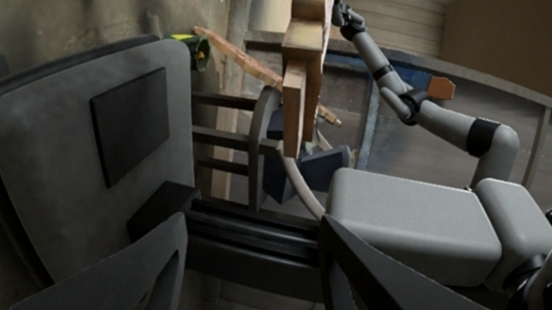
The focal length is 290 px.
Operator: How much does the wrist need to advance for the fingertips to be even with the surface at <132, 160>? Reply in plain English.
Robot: Around 324 millimeters to go.
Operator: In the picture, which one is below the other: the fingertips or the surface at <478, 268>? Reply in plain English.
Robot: In the picture, the surface at <478, 268> is below the fingertips.
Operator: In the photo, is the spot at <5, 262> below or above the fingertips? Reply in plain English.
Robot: In the photo, the spot at <5, 262> is below the fingertips.
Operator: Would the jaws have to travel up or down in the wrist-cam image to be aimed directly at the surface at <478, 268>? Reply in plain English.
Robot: I'd say down.
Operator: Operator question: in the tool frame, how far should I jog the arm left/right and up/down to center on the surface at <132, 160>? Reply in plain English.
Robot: Move the gripper 205 millimeters to the left and 156 millimeters down.
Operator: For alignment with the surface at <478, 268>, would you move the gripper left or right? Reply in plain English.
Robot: Hmm, right.
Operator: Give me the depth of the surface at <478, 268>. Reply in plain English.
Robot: Close to 313 millimeters.
